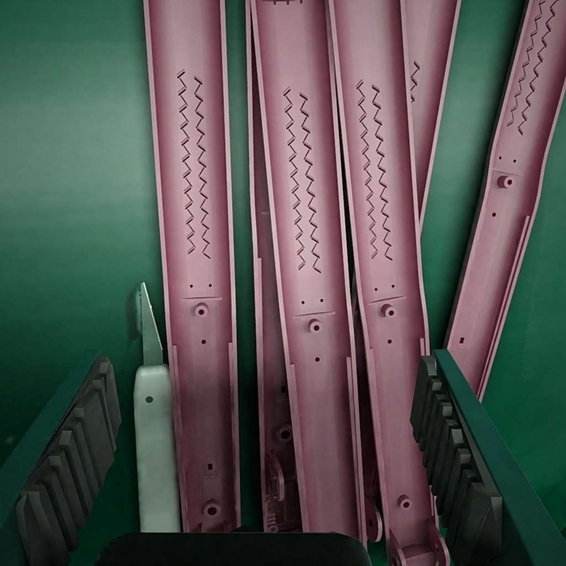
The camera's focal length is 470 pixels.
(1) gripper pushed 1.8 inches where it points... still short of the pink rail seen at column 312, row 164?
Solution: yep
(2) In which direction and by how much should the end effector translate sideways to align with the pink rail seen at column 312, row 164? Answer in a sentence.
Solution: To be in line with the pink rail seen at column 312, row 164, the fingertips should slide 0.6 inches right.
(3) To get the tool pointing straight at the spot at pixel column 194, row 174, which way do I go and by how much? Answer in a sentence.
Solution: To aim the arm at the spot at pixel column 194, row 174, jog it 1.2 inches left and 1.3 inches up.
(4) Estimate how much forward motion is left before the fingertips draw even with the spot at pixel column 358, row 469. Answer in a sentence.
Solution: For the fingertips to be even with the spot at pixel column 358, row 469, the arm must advance 1.5 inches.
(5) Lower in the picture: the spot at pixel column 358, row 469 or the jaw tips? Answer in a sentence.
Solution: In the picture, the spot at pixel column 358, row 469 appears lower than the jaw tips.
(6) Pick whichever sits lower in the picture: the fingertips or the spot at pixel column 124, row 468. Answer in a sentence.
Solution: In the picture, the spot at pixel column 124, row 468 appears lower than the fingertips.
